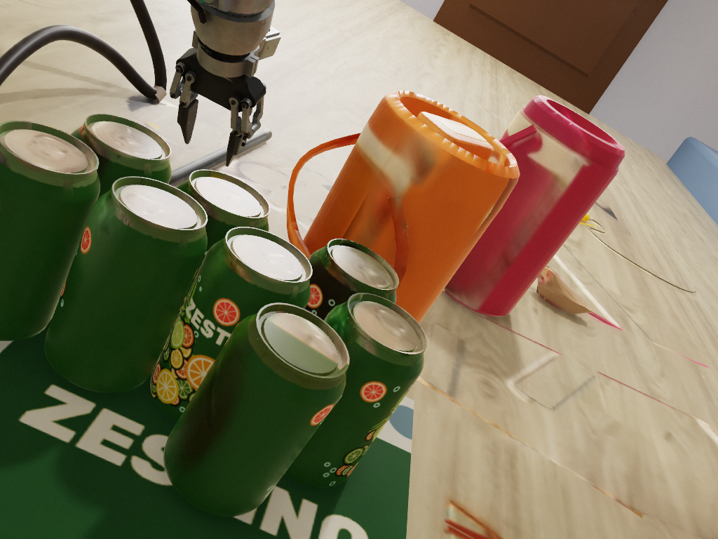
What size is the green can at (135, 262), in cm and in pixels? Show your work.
True size ≈ 12.8 cm
Edge pixels: (88, 389), (166, 183)
Apparent size = √((166 - 88)² + (389 - 183)²) = 220 px
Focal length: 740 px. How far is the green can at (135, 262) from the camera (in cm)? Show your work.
Depth = focal length × true size / apparent size = 740 × 12.8 / 220 = 43.1 cm
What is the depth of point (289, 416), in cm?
36.6
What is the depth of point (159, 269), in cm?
40.1
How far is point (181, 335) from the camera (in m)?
0.434
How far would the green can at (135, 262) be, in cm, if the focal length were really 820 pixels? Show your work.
Depth = focal length × true size / apparent size = 820 × 12.8 / 220 = 47.7 cm
